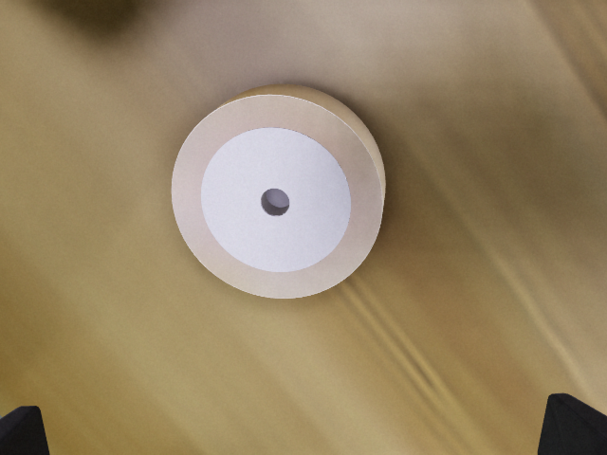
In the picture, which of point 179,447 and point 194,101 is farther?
point 179,447

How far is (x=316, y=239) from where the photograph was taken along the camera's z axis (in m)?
0.26

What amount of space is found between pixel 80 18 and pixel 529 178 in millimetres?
180

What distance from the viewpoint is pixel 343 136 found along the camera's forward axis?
249mm

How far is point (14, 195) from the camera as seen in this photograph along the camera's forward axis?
303mm

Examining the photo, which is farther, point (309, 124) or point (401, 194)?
point (401, 194)

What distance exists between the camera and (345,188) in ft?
0.84

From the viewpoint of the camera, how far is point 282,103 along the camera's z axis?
0.814 feet

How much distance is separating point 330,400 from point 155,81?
6.09 inches

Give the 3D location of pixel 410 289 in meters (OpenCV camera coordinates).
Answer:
(0.044, 0.025, 0.291)

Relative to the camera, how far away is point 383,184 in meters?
0.26

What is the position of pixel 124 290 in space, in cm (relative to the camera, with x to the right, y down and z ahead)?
(-7.7, 2.7, 31.1)

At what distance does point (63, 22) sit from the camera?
10.78 inches

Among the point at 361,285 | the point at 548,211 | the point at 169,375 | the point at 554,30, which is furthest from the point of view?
the point at 169,375

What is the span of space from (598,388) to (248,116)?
182 mm

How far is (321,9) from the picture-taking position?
0.26 metres

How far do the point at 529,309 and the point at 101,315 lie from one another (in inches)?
7.19
